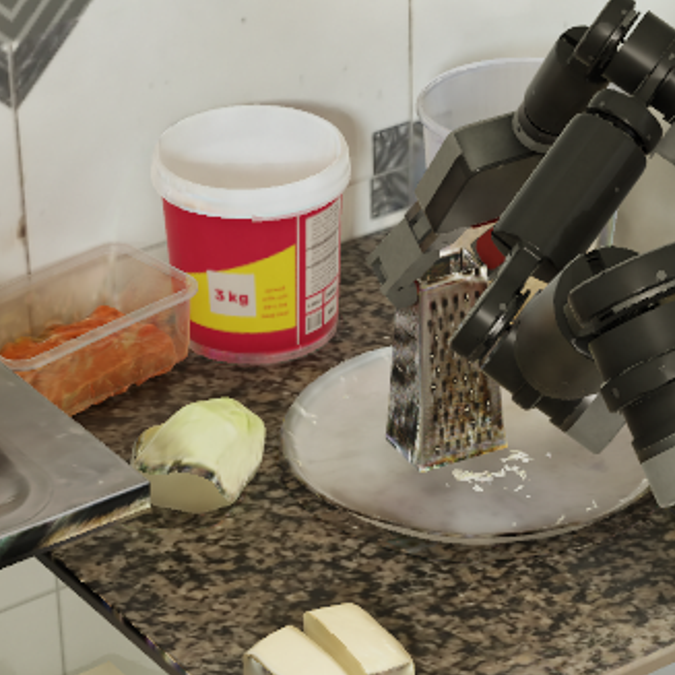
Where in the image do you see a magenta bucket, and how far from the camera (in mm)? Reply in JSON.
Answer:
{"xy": [269, 287], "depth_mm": 2825}

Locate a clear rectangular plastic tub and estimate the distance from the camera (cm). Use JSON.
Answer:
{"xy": [54, 287], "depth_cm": 286.9}

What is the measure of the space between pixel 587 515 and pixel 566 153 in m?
0.477

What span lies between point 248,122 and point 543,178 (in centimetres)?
73.3

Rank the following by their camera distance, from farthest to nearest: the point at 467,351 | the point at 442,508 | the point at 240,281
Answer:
the point at 240,281 > the point at 442,508 > the point at 467,351

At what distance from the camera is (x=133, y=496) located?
2349mm

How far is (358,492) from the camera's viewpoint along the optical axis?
2.659 meters

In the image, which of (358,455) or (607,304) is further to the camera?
(358,455)

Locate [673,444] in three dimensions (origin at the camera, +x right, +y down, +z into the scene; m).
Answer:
(0.210, 0.067, 1.923)

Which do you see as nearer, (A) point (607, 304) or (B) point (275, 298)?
(A) point (607, 304)

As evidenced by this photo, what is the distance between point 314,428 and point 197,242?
0.208 meters

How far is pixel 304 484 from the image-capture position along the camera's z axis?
8.662 feet

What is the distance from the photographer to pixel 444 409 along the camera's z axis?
2.672 m

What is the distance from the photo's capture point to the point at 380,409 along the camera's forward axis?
109.49 inches

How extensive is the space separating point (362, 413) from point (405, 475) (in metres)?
0.114

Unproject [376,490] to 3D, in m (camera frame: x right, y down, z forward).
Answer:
(0.034, 0.132, 2.661)

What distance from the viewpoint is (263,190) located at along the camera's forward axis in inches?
108.98

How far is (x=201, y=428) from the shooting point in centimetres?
260.6

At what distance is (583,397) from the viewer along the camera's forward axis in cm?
219.7
